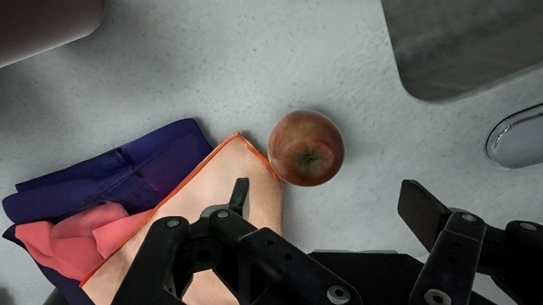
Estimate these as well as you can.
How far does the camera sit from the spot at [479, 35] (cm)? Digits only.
34.5
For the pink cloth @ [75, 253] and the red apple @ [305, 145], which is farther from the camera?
pink cloth
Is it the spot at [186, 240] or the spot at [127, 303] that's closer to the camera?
spot at [127, 303]
